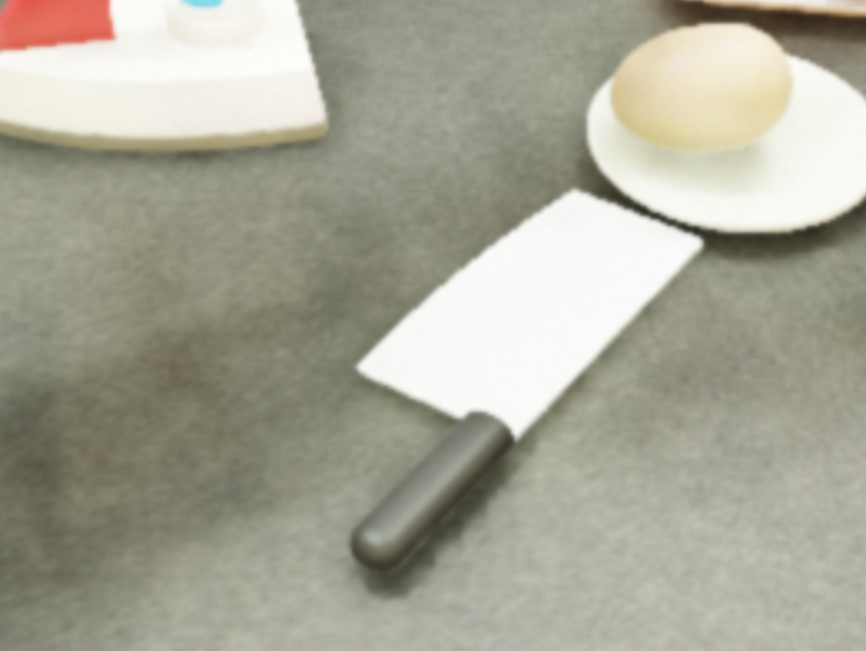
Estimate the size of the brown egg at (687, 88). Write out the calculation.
Physical span ≈ 5.9 cm
Edge pixels: (610, 88), (793, 88)
Apparent span = 793 - 610 = 183 px
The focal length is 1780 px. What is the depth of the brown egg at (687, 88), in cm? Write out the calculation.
Depth = focal length * physical span / apparent span = 1780 * 5.9 / 183 = 57.4 cm
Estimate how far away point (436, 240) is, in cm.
57.0
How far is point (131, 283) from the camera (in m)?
0.553
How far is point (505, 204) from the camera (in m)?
0.584
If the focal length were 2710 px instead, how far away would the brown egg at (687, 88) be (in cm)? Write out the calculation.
Depth = focal length * physical span / apparent span = 2710 * 5.9 / 183 = 87.4 cm
